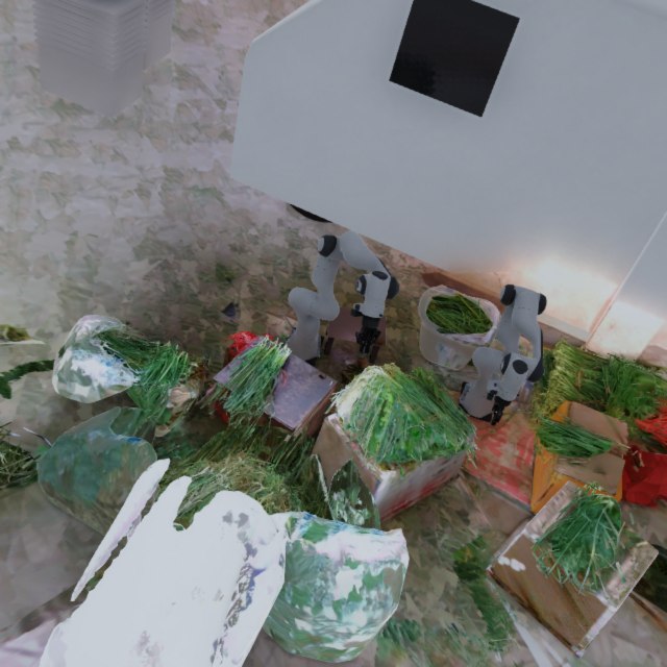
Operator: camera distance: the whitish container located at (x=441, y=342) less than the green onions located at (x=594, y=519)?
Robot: No
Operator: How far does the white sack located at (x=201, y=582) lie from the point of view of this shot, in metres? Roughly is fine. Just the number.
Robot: 2.5
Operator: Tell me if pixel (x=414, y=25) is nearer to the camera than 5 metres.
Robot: Yes
